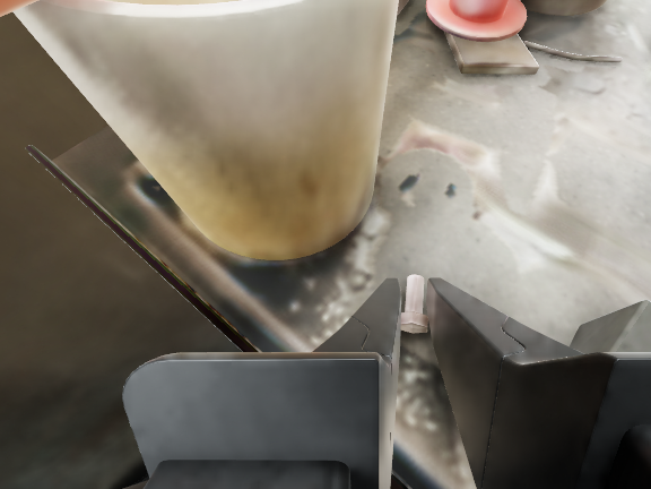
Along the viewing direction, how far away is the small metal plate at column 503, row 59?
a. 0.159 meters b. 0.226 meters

a

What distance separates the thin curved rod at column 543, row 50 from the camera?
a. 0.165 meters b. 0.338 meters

a

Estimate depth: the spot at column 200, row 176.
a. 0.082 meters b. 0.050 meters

a

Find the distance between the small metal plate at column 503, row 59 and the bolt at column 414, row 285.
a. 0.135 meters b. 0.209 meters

a

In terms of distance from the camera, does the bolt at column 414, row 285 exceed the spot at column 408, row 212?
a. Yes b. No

b

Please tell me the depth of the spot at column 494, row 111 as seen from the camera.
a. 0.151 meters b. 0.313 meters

a

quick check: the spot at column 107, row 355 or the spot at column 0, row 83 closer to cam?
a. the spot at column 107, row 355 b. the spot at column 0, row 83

b

